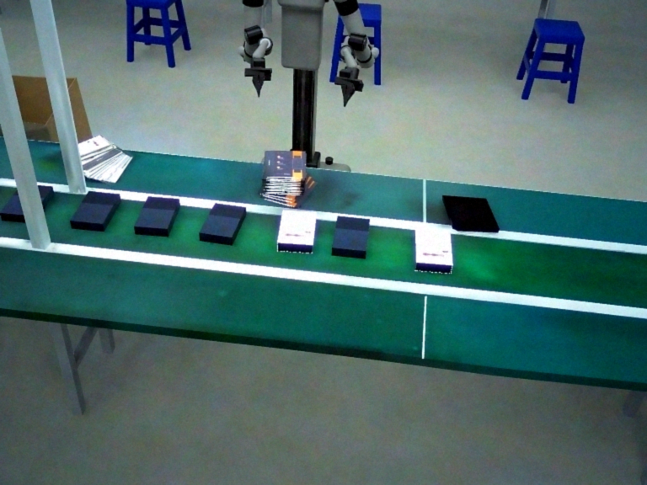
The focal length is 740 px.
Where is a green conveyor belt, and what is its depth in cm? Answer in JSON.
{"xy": [617, 273], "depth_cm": 231.1}
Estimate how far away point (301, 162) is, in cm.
259.5
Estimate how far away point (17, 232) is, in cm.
234.8
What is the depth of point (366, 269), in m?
2.277
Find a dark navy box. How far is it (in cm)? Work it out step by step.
Pixel: (161, 221)
Edge pixels: (139, 215), (175, 217)
Apparent size = sqrt((175 - 139)^2 + (217 - 215)^2) = 36 px
Physical size ≈ 11.6 cm
Depth = focal length * physical size / apparent size = 740 * 11.6 / 36 = 238.4 cm
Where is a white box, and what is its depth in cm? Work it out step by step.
Pixel: (433, 253)
Edge pixels: (414, 248), (450, 245)
Apparent size = sqrt((450 - 414)^2 + (248 - 245)^2) = 36 px
Physical size ≈ 11.6 cm
Depth = focal length * physical size / apparent size = 740 * 11.6 / 36 = 238.4 cm
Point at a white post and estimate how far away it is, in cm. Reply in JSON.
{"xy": [57, 87], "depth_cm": 228.7}
